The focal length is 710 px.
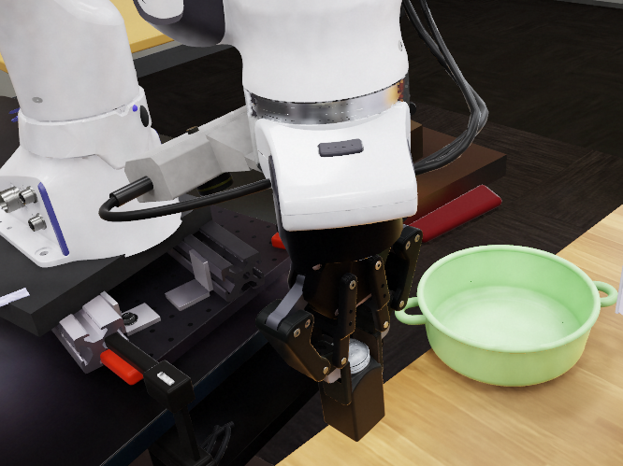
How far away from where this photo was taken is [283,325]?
0.402 metres

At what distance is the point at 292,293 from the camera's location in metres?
0.415

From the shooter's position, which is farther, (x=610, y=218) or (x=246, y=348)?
(x=610, y=218)

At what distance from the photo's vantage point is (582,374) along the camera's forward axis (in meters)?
0.603

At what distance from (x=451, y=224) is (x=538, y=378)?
1.602m

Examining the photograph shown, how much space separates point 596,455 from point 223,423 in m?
0.359

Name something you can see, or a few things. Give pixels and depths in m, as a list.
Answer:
- light green bowl [495, 311]: 0.681 m

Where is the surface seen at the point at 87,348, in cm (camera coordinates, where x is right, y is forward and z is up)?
(-20.4, 64.8, -10.6)

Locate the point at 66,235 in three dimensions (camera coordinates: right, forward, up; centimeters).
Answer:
(-23.3, 67.8, -0.3)

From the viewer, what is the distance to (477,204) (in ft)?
7.321

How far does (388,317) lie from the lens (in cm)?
47.8

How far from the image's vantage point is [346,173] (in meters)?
0.324

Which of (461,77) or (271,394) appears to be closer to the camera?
(461,77)

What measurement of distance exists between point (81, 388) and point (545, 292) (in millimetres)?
445

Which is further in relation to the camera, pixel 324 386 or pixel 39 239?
pixel 39 239

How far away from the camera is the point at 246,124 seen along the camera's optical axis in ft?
1.412

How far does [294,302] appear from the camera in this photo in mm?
411

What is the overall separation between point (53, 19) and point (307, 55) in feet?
1.131
